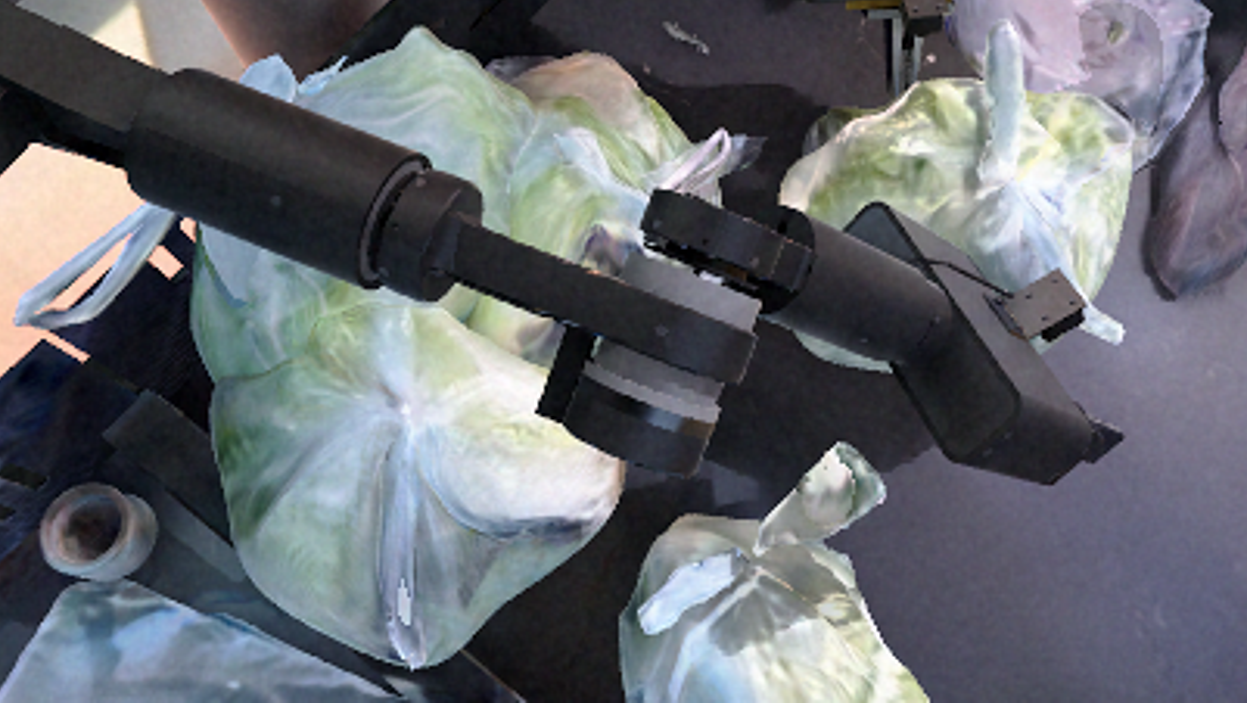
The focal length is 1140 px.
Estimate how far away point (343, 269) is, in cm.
44.1
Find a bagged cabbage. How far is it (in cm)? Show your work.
Position in the image: (433, 489)
Edges: (255, 584), (523, 361)
Size in pixels = √((523 - 255)² + (584 - 361)²) = 349 px
Real size ≈ 18.8 cm
Depth = focal length · real size / size in pixels = 1140 · 18.8 / 349 = 61.4 cm
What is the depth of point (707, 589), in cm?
57.6
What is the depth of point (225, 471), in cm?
62.4
